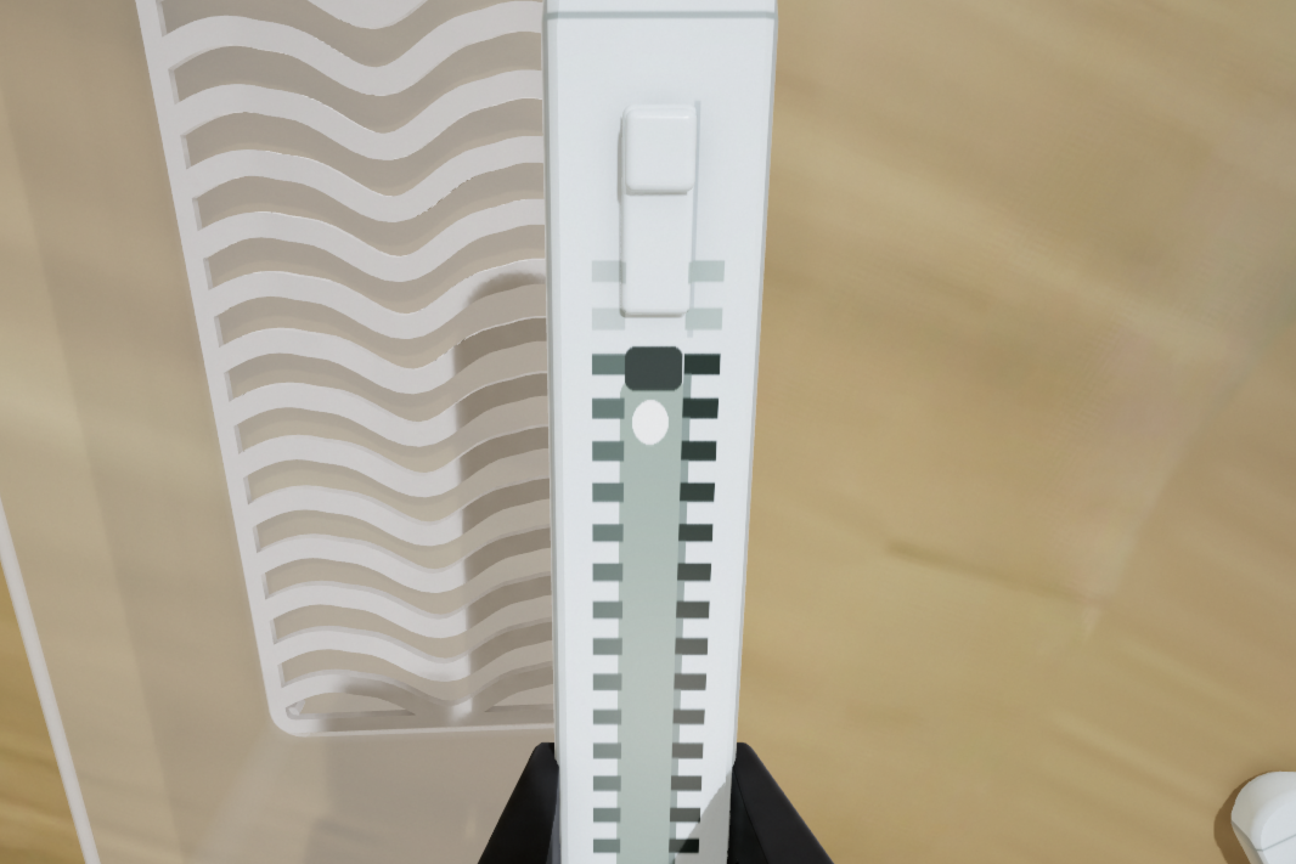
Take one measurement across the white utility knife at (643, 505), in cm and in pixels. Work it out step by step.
True span ≈ 2.2 cm
Opposite edges: (549, 505), (749, 505)
Span in pixels = 749 − 549 = 200 px
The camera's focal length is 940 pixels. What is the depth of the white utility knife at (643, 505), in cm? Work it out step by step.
Distance from the camera = focal length × true span / span in pixels = 940 × 2.2 / 200 = 10.3 cm
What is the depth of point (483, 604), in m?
0.21
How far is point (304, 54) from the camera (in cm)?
16.9
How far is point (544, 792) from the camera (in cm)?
11.1
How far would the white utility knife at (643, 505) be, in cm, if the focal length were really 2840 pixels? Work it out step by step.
Distance from the camera = focal length × true span / span in pixels = 2840 × 2.2 / 200 = 31.2 cm
